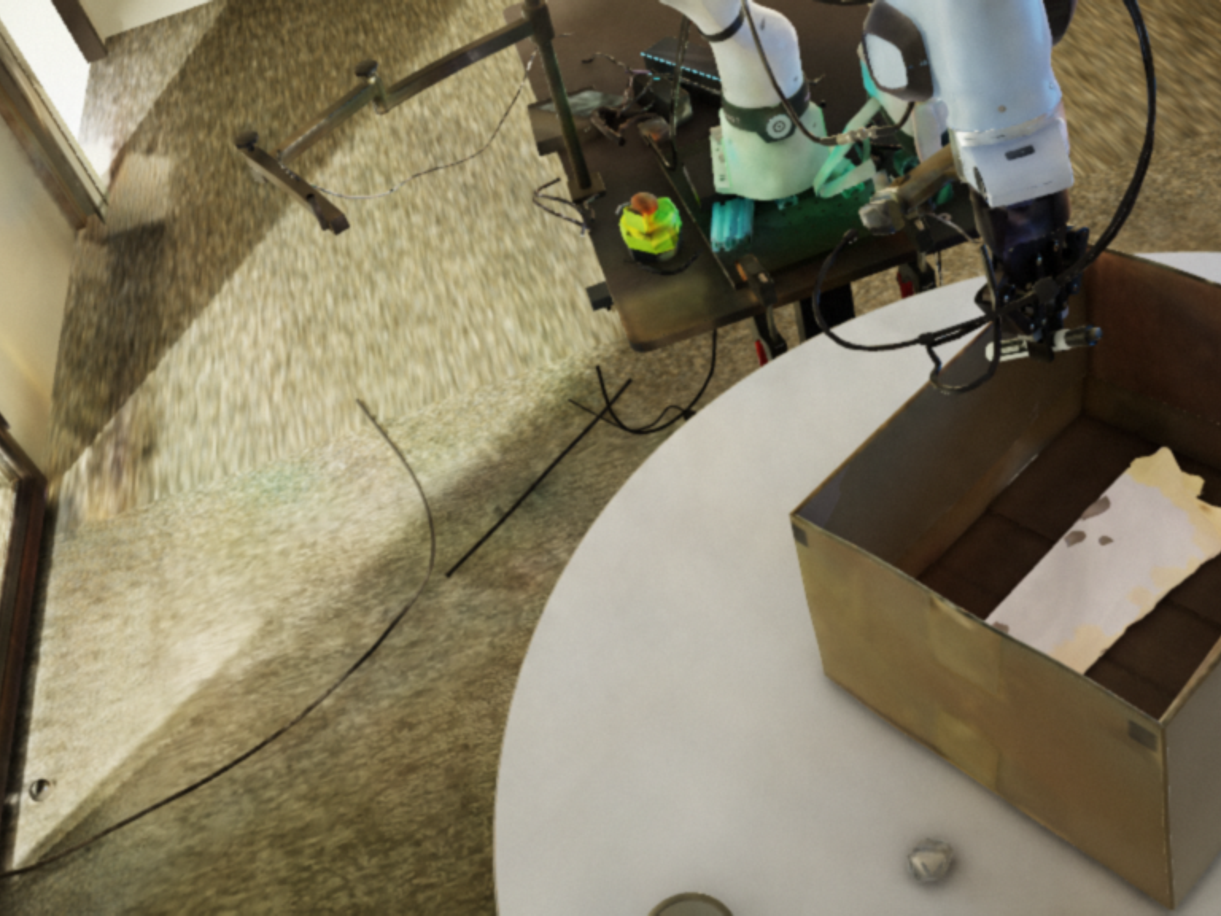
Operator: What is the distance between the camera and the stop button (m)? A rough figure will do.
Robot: 1.8m
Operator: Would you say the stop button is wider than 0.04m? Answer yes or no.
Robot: Yes
